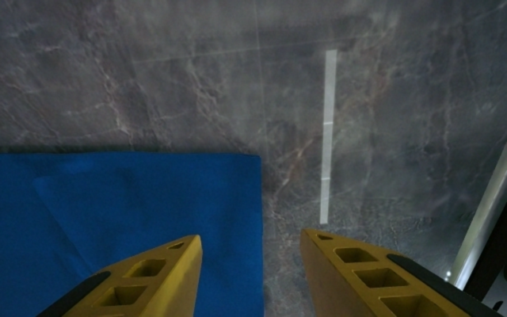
Input: Identify whether the spot at column 126, row 236 is left or right of the gripper in the image.
Output: left
Input: What distance is the spot at column 486, row 281 from the robot's fingertips?
Output: 7.3 inches
Input: How far apart sideways are the gripper tips and the spot at column 229, row 256, and in what direction?
Output: left 0.5 inches
Input: How far from the camera would you say the spot at column 126, row 236 is?
Output: 4.2 inches
Input: what's the forward distance to the spot at column 229, row 256 from the fingertips along the gripper's axis
Output: 0.6 inches
